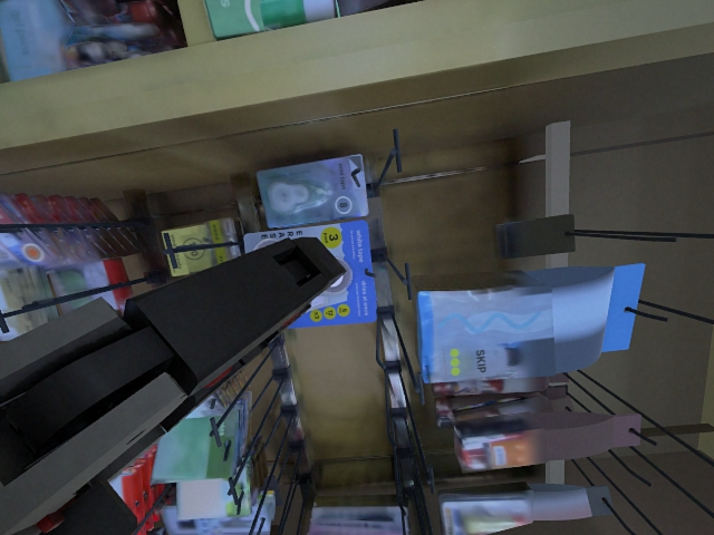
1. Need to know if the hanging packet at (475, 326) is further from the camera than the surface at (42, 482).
Yes
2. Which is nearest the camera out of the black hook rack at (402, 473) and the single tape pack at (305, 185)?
single tape pack
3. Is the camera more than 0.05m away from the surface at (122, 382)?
Yes
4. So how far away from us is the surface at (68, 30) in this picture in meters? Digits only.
0.259
